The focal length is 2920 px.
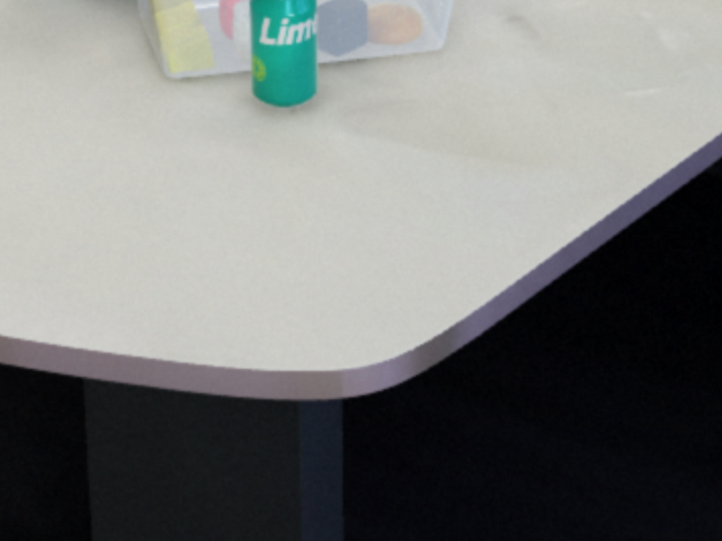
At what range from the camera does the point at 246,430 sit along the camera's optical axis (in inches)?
124.48

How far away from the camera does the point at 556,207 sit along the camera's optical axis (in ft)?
8.711

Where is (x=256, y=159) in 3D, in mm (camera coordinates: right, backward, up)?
(-98, -2737, 104)

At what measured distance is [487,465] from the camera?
3.626 meters

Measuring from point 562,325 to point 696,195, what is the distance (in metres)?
0.417

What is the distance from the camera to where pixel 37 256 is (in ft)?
8.472

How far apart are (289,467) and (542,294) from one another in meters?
0.909

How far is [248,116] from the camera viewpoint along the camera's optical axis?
2.811 meters

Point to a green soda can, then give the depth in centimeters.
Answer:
[274,61], 279.0 centimeters

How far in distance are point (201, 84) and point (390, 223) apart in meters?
0.333

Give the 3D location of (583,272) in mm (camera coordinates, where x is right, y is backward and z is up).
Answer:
(306, -4029, -3)

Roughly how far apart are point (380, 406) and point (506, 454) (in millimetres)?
192

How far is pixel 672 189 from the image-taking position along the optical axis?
273.3 cm

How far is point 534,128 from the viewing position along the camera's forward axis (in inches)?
109.78

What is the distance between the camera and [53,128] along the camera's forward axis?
2.790 meters
